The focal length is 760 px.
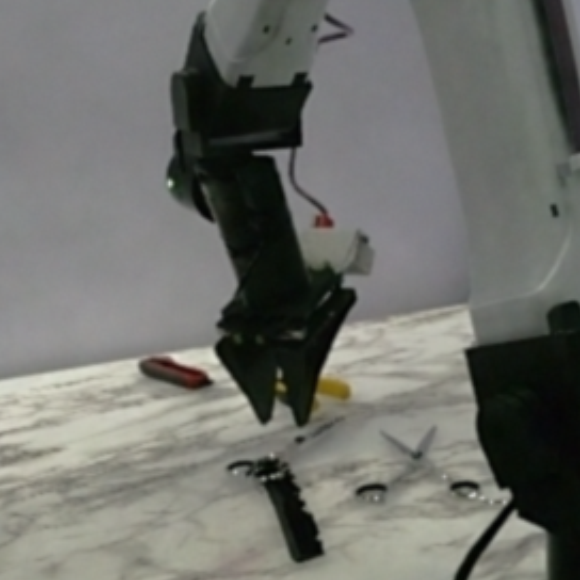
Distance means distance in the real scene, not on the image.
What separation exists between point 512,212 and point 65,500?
44.1 cm

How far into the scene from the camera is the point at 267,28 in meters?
0.480

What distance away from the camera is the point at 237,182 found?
55.2 cm

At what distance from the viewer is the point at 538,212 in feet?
0.968

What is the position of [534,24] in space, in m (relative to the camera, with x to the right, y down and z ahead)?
(0.094, -0.100, 0.303)

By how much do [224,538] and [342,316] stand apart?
0.218 m

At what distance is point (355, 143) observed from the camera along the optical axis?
3.534ft

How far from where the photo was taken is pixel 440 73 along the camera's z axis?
1.092ft

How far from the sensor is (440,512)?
0.487 m

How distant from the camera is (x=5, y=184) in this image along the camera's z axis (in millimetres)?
1003

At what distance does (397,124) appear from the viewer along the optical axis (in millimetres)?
1085

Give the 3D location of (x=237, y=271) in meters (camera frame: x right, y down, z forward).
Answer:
(-0.039, -0.011, 0.594)
